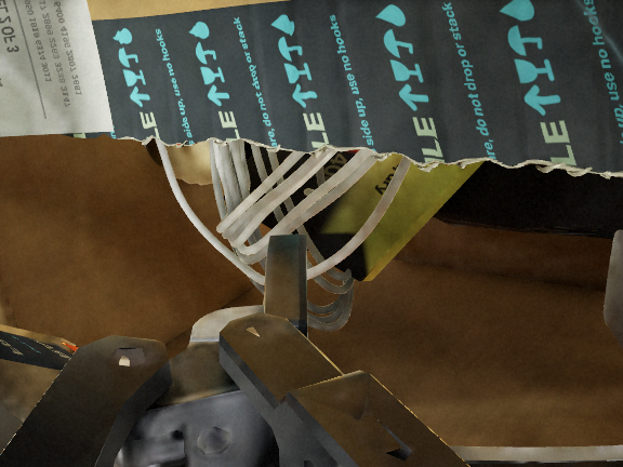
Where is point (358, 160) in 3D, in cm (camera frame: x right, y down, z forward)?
(1.4, -2.2, 25.0)

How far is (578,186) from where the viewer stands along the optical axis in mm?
279

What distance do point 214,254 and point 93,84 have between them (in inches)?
8.92

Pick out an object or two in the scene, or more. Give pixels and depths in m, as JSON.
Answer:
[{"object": "white coil", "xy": [246, 225], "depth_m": 0.300}]

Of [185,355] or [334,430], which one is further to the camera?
[185,355]

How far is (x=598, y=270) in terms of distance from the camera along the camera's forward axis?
41.3 centimetres

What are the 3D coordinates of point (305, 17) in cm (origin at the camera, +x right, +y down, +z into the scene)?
(-0.1, -5.2, 19.6)

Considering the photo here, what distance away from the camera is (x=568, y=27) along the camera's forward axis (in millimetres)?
153

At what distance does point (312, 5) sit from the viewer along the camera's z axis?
19.4cm

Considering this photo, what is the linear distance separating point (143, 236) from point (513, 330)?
0.639ft

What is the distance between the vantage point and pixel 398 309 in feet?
1.434

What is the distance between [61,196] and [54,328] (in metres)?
0.063

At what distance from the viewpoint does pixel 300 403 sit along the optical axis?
0.317 ft

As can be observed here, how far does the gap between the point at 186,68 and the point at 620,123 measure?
120 millimetres

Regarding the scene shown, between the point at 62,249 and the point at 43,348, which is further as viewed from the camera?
the point at 62,249

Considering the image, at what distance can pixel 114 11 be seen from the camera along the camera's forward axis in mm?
238

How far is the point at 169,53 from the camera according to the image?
22.8 centimetres

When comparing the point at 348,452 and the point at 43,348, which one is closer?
the point at 348,452
